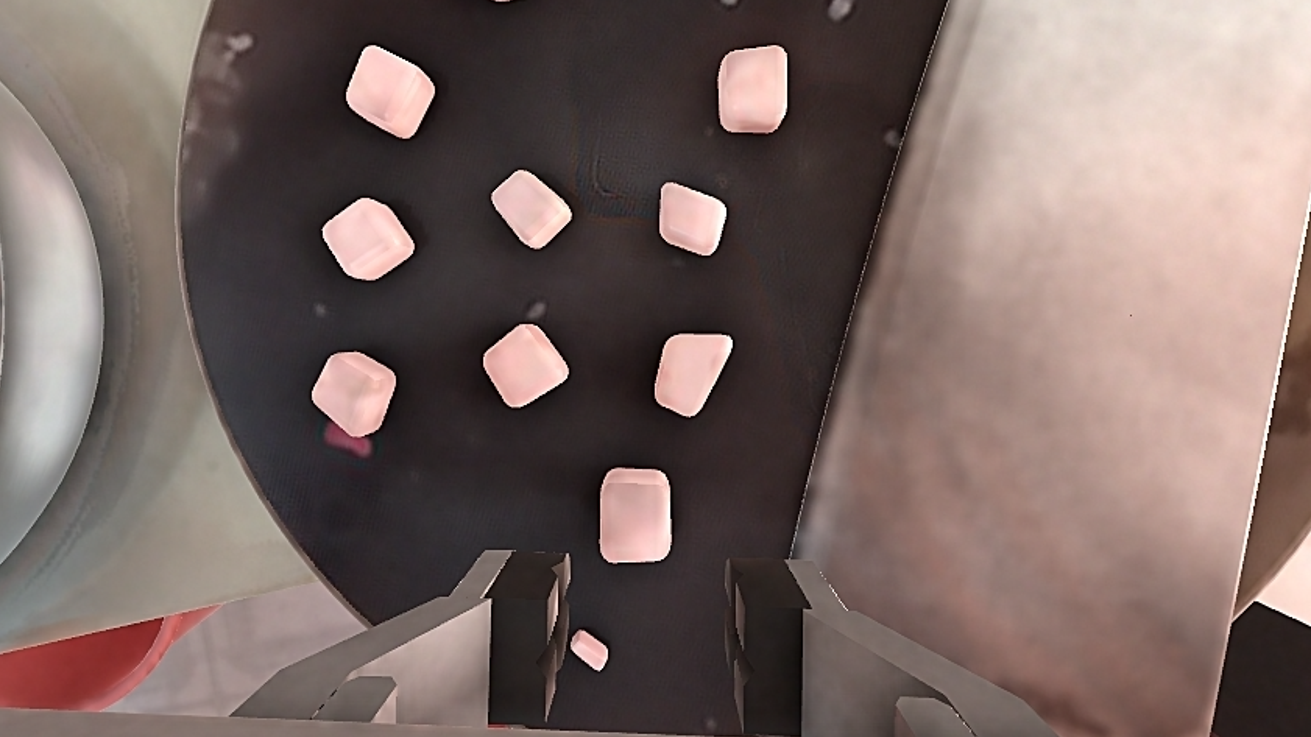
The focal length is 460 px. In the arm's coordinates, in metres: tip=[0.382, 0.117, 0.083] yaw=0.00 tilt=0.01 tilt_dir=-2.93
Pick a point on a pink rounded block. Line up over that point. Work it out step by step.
Pink rounded block: at (639, 513)
Spot straight below the gripper: (649, 538)
Offset right in the picture ≈ -0.002 m
Offset up in the picture ≈ 0.005 m
Picture right, in the arm's axes = (cos(yaw), sin(yaw)) = (cos(0.00), sin(0.00)) = (1.000, 0.000)
Picture up, in the arm's axes = (-sin(yaw), cos(yaw)) = (0.000, 1.000)
Move = offset right × picture right + offset up × picture up = -0.002 × (1.000, 0.000) + 0.005 × (0.000, 1.000) = (-0.002, 0.005) m
New position = tip + move = (0.382, 0.117) + (-0.002, 0.005) = (0.380, 0.122) m
Length of the move = √((-0.002)² + 0.005²) = 0.005 m
Lined up before the move (within 0.02 m)? 0.005 < 0.02, so yes
